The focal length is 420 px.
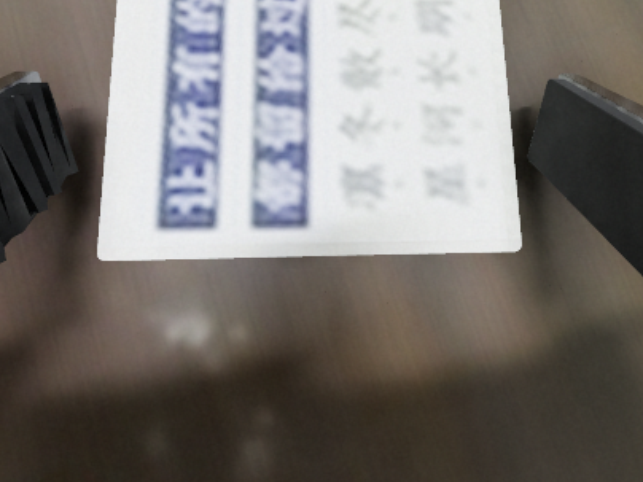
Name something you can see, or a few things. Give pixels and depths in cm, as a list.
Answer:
- white postcard [389,86]: 9.3 cm

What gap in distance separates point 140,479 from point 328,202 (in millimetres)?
66

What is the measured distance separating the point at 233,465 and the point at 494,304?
65 mm

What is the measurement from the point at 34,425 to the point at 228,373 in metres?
0.04

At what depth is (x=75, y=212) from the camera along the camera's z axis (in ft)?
0.31

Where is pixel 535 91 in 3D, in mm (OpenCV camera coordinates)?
(54, -38, 96)

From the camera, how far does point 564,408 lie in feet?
0.33

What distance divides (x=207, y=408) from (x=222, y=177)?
4.8 cm

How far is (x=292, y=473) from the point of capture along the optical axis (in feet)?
0.32

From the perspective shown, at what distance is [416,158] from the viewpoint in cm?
9.3

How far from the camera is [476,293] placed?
0.10 metres

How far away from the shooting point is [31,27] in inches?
3.66

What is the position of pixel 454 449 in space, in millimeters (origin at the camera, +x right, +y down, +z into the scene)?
(30, 42, 99)

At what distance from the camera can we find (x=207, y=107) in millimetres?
93

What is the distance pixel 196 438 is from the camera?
9.8 centimetres
